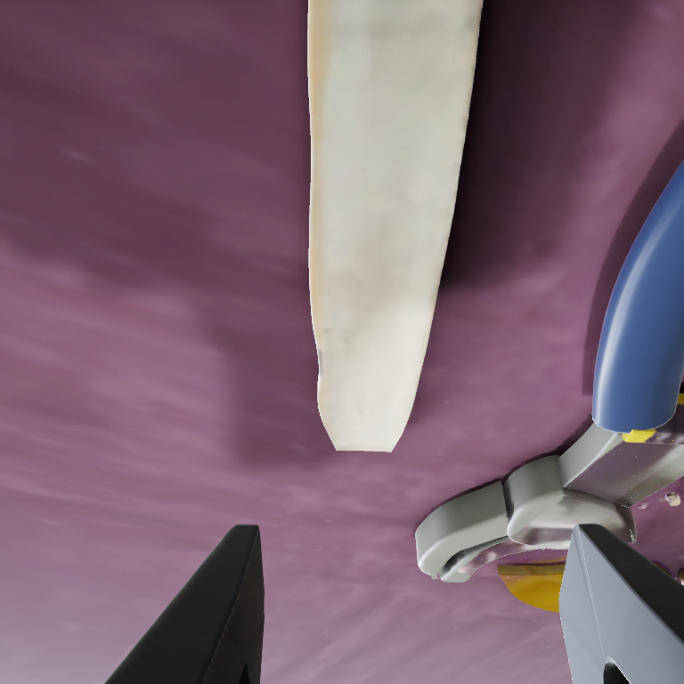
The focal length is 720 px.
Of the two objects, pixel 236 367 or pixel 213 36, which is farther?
pixel 236 367

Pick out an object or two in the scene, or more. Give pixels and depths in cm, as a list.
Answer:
- long flat whitish strip (379, 176): 12.5 cm

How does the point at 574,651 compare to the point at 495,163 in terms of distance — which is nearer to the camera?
the point at 574,651

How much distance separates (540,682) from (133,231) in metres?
0.328

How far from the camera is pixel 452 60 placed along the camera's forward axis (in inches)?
4.30

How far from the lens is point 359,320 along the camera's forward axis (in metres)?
0.152

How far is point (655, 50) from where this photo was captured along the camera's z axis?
11.4 centimetres

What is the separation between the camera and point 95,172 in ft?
0.427

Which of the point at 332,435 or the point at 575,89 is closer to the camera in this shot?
the point at 575,89

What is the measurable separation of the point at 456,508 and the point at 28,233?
0.464 ft

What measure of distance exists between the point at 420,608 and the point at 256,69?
233 millimetres

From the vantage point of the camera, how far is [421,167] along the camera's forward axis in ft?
0.406

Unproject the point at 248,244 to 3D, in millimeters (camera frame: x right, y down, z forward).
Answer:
(-19, -19, 143)

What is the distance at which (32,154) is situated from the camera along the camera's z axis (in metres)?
0.127

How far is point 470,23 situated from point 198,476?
14.9 cm

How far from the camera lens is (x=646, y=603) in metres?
0.065

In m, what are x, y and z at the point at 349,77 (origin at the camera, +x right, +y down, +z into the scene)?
(0.001, -0.041, 0.111)

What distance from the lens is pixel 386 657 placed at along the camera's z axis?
332 mm
